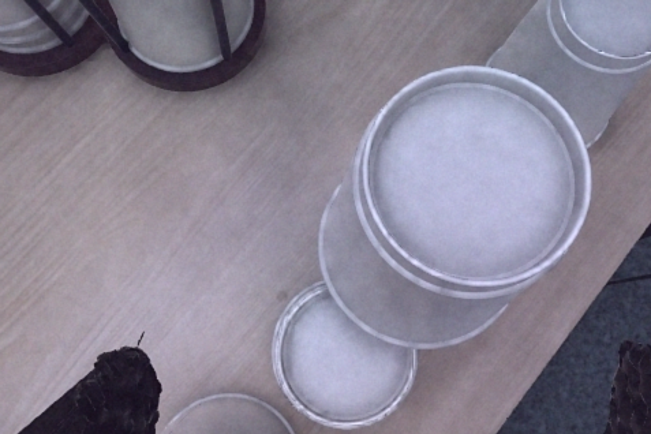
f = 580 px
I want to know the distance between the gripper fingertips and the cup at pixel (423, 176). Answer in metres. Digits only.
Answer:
0.068
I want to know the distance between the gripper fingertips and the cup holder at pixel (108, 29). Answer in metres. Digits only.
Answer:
0.322
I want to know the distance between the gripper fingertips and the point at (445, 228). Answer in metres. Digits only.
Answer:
0.061
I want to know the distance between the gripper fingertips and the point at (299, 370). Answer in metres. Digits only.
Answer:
0.159
